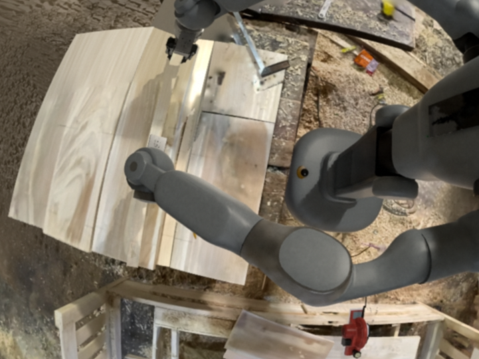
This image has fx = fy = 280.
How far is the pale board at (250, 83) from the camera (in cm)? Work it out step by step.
Actual size ≈ 25.2 cm
Edges: (207, 76), (281, 89)
Apparent size = √((281 − 207)² + (89 − 76)²) = 75 px
Depth = focal length × actual size / apparent size = 280 × 25.2 / 75 = 94.1 cm
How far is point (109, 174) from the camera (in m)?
0.835
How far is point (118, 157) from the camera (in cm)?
84.0
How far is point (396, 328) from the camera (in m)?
1.313
